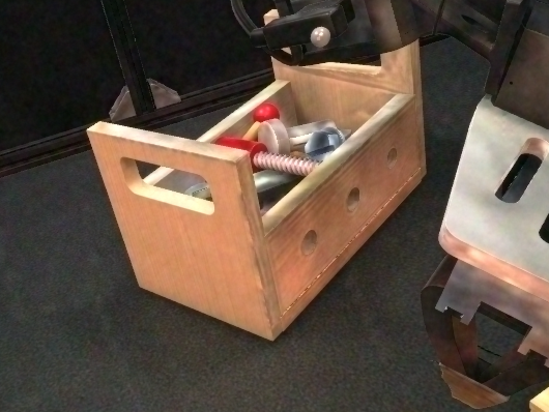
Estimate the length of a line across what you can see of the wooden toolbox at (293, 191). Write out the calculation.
Real size ≈ 23.1 cm
Endpoints: (126, 248), (424, 147)
Size in pixels = √((424 - 126)² + (248 - 147)²) = 315 px
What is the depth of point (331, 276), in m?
0.465
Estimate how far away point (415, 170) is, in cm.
52.4
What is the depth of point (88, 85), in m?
0.706
